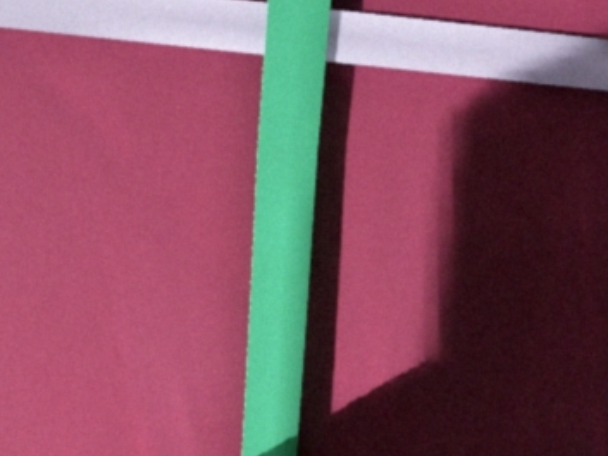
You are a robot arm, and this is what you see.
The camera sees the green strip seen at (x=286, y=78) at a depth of 10 centimetres.
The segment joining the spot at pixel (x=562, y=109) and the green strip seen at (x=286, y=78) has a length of 5 centimetres.
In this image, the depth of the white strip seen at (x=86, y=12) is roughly 10 centimetres.
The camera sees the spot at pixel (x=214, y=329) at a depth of 10 centimetres.
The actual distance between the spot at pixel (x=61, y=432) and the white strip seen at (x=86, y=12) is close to 7 centimetres.
